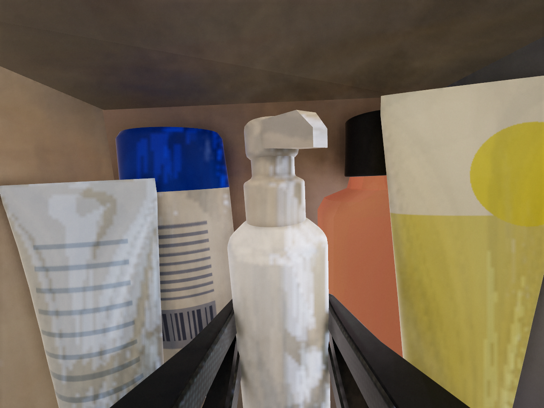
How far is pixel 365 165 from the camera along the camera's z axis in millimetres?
98

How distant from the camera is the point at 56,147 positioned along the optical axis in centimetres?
9.6

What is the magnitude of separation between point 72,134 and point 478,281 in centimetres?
20.2

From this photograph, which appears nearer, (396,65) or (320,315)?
(320,315)

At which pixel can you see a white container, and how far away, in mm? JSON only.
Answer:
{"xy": [97, 290], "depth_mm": 64}

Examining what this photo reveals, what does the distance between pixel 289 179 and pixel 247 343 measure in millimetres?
62

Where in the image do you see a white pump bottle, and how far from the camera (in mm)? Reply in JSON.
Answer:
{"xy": [270, 308], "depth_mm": 61}

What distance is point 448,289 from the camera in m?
0.066

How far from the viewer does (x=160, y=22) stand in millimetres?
60

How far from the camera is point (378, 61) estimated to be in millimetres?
88

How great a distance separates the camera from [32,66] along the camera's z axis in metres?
0.078

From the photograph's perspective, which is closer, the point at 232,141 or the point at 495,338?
the point at 495,338

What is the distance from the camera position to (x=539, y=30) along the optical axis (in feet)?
0.240

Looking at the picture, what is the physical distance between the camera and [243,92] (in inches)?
4.39

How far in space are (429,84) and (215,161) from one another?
14.0cm

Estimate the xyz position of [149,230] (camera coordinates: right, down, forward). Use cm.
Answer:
(-4.6, 1.0, 6.8)

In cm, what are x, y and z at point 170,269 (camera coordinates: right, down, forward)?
(-5.2, 3.3, 9.4)

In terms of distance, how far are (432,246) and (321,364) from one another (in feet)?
0.200

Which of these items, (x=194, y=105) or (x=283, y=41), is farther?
(x=194, y=105)
